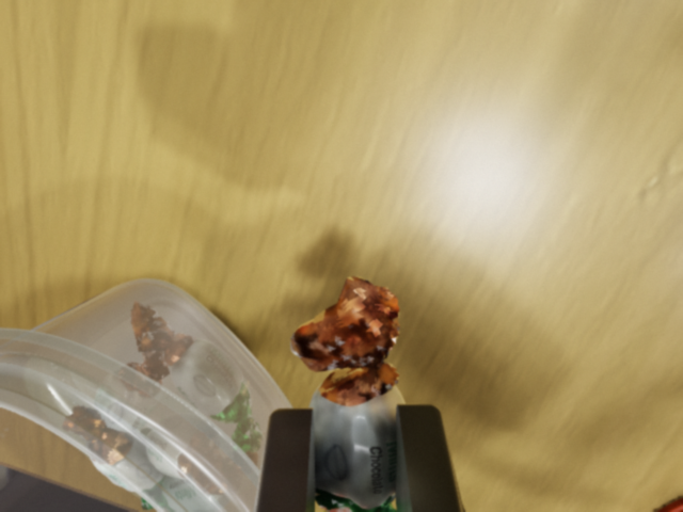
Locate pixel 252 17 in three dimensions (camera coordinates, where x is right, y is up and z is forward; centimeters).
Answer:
(-2.3, 6.1, 13.6)

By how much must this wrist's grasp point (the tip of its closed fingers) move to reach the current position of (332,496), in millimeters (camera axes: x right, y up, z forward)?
(-4, -9, 2)

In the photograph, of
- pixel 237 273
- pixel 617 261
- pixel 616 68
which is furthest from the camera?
pixel 237 273

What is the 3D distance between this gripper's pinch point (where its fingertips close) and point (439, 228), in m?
0.076

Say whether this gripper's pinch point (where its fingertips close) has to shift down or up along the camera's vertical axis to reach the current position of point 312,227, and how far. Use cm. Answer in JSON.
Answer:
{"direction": "up", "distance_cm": 4.2}

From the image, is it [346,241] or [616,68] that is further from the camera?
[346,241]

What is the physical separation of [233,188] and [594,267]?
0.107 meters

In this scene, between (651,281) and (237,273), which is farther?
(237,273)

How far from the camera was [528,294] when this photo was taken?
0.156 m

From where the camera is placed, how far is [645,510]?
182 mm

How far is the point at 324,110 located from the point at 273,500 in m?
0.103

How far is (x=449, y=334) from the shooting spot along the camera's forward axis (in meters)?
0.166

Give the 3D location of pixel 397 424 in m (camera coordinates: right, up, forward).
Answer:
(0.009, -0.028, 0.088)

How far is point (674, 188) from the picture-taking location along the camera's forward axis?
136 mm

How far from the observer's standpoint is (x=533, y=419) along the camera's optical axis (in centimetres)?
17.4

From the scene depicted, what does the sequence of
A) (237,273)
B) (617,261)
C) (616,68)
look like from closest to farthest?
(616,68), (617,261), (237,273)

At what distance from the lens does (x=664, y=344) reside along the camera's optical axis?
0.155 meters

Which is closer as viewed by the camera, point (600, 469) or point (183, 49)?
point (183, 49)

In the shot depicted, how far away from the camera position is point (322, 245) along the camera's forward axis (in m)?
0.161

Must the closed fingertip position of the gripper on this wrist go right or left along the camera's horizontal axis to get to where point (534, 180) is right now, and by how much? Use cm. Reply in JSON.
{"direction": "right", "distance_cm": 4.9}

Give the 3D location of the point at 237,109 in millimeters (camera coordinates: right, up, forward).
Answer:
(-29, 41, 147)

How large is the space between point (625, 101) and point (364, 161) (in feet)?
0.219

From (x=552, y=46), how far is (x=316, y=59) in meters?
0.058

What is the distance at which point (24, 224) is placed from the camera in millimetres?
176

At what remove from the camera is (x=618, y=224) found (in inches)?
5.61

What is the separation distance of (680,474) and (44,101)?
0.232 m

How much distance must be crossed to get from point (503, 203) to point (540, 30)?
0.044 meters
